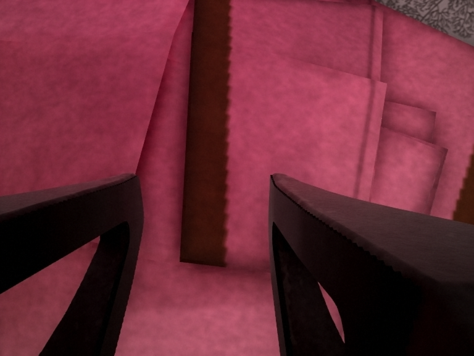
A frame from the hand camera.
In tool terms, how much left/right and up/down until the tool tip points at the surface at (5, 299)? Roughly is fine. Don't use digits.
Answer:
left eight centimetres; down five centimetres
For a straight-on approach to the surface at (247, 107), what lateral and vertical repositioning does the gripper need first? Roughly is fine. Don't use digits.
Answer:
right one centimetre; up one centimetre
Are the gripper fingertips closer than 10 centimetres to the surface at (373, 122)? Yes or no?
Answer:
yes
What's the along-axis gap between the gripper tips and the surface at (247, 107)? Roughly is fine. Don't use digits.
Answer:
five centimetres
